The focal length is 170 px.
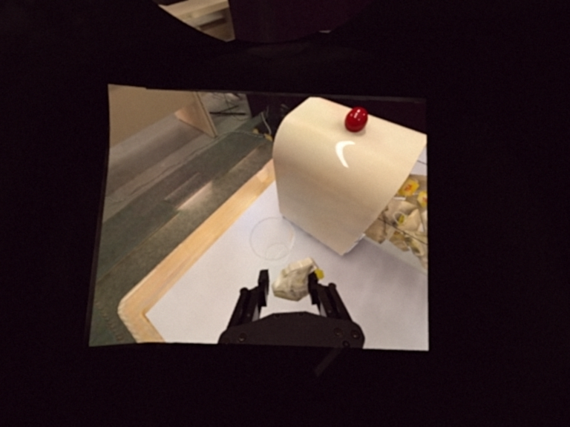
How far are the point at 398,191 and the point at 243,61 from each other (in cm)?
28.6

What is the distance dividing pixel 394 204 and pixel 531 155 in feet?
0.86

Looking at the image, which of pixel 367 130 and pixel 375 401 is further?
pixel 367 130

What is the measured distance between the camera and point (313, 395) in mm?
17

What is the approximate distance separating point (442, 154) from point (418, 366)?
17mm

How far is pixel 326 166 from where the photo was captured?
19.3 centimetres

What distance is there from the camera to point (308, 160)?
0.663ft

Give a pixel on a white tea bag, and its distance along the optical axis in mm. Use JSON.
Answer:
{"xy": [295, 283], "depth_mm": 154}

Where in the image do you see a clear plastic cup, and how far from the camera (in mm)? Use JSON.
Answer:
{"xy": [270, 234], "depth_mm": 319}

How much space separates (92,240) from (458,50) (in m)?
0.03

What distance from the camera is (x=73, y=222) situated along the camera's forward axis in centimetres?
1.2

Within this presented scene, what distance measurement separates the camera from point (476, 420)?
0.01 metres

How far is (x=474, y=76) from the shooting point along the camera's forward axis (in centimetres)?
1.1

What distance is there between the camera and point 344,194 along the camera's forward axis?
196mm

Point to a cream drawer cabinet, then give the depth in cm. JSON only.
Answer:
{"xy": [321, 144], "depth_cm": 19.2}

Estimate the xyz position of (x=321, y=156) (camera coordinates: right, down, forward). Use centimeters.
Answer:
(4.2, -6.5, 19.2)

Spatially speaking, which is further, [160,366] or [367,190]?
[367,190]

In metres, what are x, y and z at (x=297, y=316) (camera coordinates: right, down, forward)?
(0.009, 0.071, 0.116)

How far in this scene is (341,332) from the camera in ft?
0.34

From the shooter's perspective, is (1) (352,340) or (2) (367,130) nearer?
(1) (352,340)
